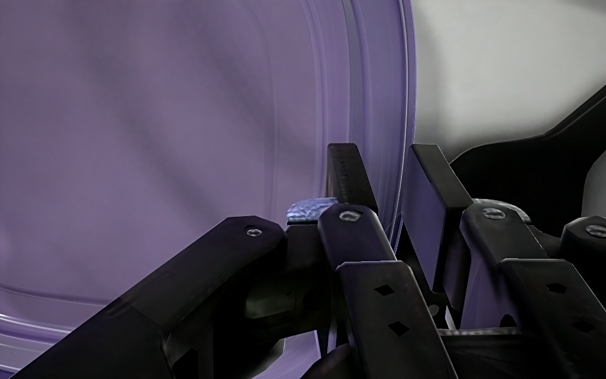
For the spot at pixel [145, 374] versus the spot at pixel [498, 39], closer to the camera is the spot at pixel [145, 374].
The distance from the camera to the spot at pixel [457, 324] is 13.4 cm.
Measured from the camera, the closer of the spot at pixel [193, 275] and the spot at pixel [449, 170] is the spot at pixel [193, 275].
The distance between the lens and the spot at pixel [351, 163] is 15.4 cm.
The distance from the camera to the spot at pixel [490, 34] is 24.3 cm.
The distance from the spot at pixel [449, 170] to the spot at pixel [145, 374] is 9.1 cm.
